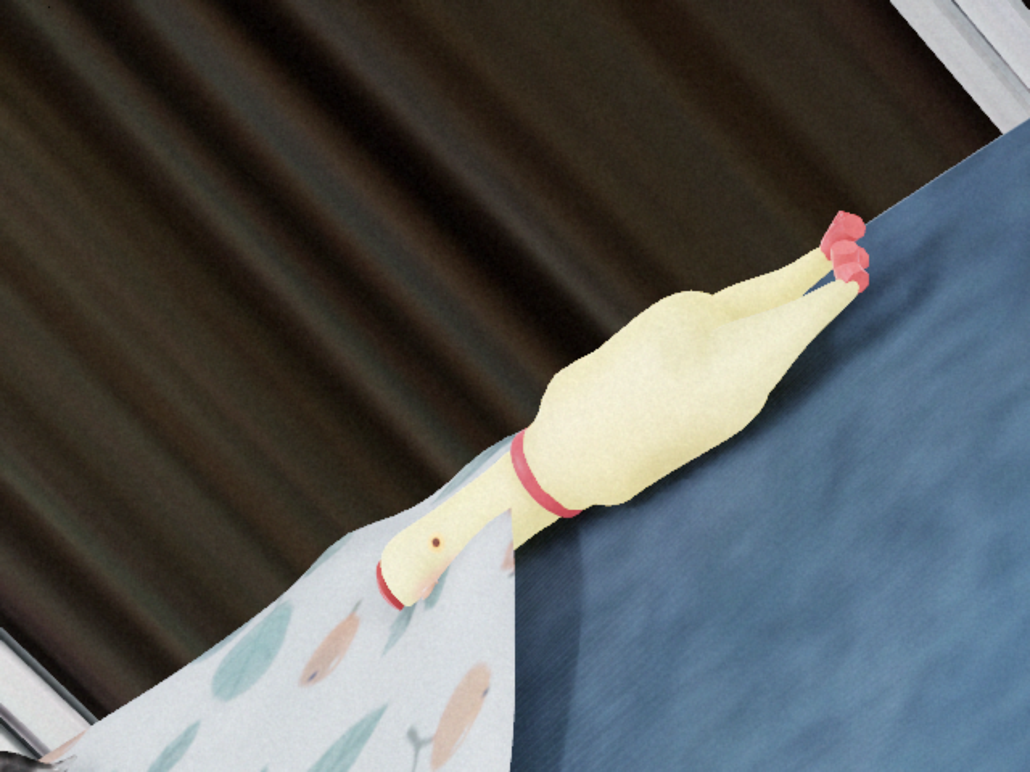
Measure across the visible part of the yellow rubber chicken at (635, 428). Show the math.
True size ≈ 3.3 cm
Endpoints: (587, 355), (666, 474)
Size in the image = √((666 − 587)² + (474 − 355)²) = 143 px
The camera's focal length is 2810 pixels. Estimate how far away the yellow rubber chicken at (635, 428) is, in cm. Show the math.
Distance = focal length × true size ÷ size in the image = 2810 × 3.3 ÷ 143 = 64.8 cm
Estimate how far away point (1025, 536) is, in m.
0.511
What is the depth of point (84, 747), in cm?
76.0
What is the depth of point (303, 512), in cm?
102.6
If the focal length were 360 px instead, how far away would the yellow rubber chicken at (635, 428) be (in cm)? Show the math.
Distance = focal length × true size ÷ size in the image = 360 × 3.3 ÷ 143 = 8.3 cm
